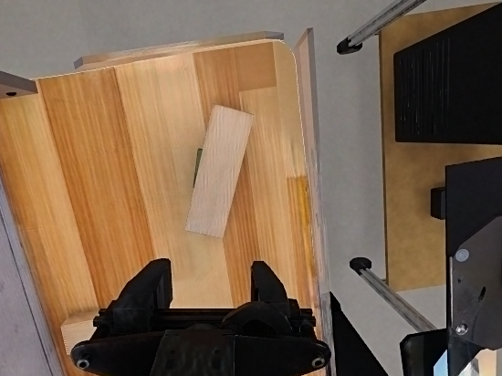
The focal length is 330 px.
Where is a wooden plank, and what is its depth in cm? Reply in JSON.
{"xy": [210, 193], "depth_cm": 23.3}
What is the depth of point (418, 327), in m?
0.58
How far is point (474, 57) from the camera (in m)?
0.42
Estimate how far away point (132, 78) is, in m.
0.26
